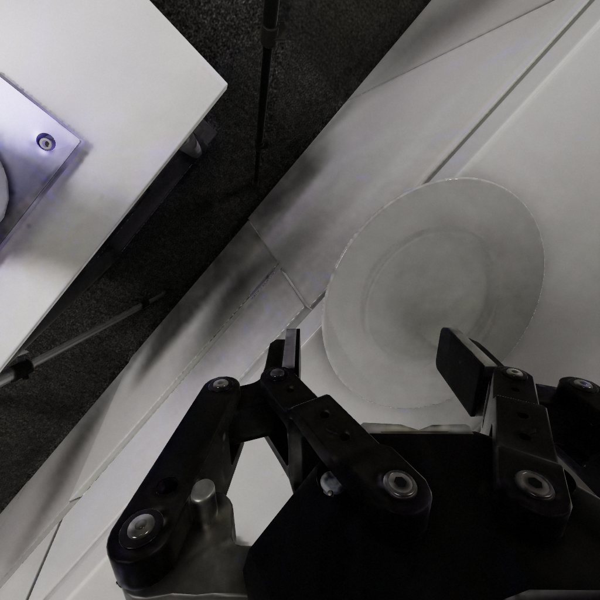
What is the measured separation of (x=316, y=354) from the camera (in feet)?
1.122

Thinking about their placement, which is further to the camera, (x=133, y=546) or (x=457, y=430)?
(x=457, y=430)

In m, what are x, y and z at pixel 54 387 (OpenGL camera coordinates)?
(-0.890, -0.315, -1.202)

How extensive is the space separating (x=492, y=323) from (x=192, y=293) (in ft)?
2.655

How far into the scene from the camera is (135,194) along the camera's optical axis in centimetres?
41.1

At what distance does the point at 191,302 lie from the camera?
0.898 metres

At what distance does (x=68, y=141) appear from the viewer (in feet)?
1.199

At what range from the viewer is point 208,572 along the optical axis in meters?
0.064

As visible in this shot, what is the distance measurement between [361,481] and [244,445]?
33.1 cm

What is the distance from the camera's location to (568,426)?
0.106 meters

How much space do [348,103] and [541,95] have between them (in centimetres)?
73.6

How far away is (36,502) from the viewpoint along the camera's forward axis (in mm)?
848

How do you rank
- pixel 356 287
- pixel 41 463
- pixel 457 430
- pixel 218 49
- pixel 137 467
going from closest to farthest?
1. pixel 457 430
2. pixel 356 287
3. pixel 137 467
4. pixel 218 49
5. pixel 41 463

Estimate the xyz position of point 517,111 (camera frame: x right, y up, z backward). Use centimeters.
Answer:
(19.7, 17.1, -30.1)

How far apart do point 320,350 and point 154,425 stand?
0.347 metres

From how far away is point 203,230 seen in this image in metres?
1.131

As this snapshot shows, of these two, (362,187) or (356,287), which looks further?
(362,187)
